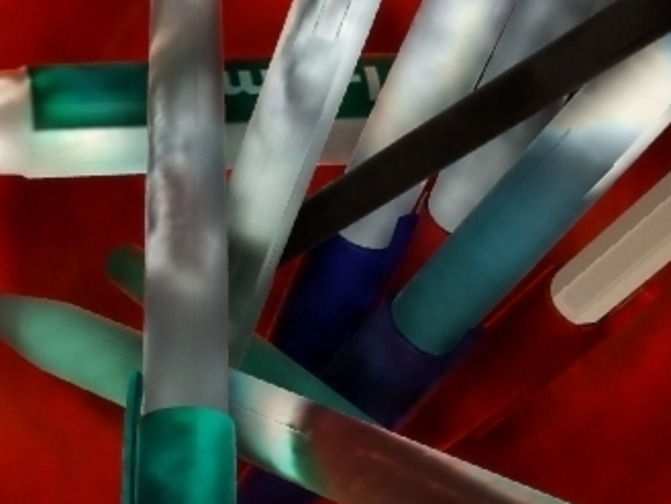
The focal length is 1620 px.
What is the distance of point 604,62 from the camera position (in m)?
0.182

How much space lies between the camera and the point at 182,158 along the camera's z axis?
206 millimetres

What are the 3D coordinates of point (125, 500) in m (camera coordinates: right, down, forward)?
(-0.025, 0.030, 0.192)

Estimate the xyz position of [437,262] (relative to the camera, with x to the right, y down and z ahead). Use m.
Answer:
(0.013, 0.001, 0.210)

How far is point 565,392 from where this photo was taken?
10.15 inches

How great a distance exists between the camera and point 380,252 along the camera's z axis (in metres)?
0.221

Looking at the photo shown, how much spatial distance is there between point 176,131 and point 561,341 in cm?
5.8

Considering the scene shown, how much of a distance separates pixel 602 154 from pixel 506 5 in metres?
0.022

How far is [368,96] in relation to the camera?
0.228 m

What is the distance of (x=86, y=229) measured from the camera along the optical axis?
0.265 m

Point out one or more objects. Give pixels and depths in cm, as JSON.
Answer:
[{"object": "whitish grey pen", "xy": [302, 54], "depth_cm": 19.6}]

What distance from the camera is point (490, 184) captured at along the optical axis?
0.210 m

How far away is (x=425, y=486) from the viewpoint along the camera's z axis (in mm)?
186
